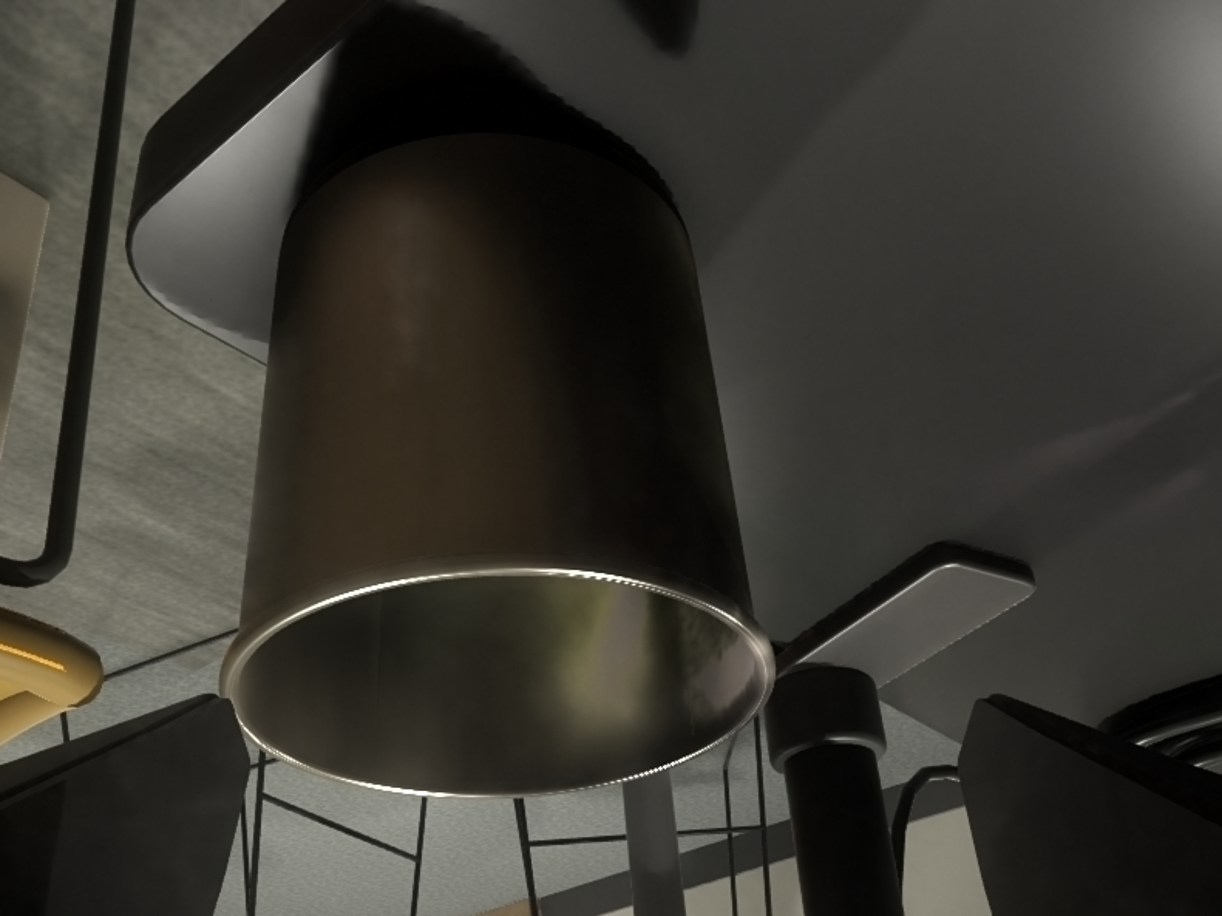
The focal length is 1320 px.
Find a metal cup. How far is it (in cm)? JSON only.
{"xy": [547, 454], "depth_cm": 14.1}
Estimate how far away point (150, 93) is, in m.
1.208
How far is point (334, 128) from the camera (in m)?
0.173
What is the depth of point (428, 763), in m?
0.184
